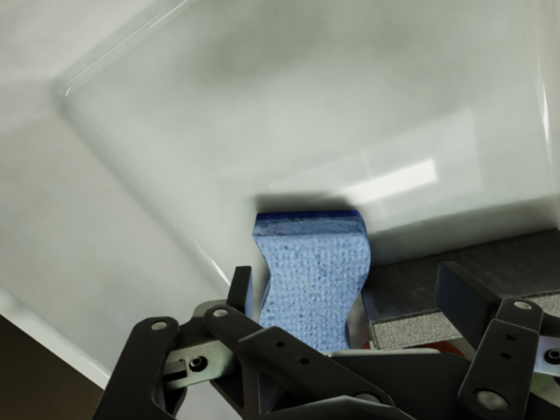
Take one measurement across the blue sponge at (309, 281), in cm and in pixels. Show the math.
Physical span ≈ 6.5 cm
Endpoints: (266, 282), (365, 280)
Apparent span = √((365 - 266)² + (282 - 280)²) = 99 px
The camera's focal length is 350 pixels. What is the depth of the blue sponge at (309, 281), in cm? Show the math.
Distance = focal length × physical span / apparent span = 350 × 6.5 / 99 = 23.0 cm
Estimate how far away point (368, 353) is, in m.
0.10
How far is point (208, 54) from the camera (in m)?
0.17
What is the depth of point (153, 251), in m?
0.21
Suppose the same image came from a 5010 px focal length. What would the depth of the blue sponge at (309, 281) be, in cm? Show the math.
Distance = focal length × physical span / apparent span = 5010 × 6.5 / 99 = 328.9 cm
